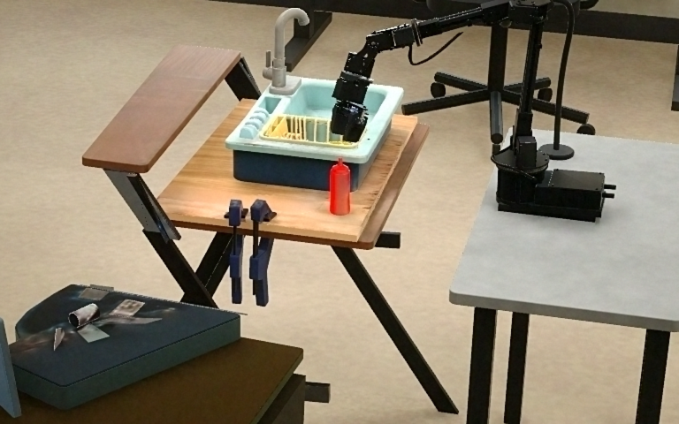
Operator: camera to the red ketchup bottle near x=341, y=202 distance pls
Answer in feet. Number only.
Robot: 9.4
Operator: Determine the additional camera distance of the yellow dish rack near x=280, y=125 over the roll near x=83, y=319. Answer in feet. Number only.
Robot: 1.6
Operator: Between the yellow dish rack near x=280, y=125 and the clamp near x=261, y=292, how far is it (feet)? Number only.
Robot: 1.1
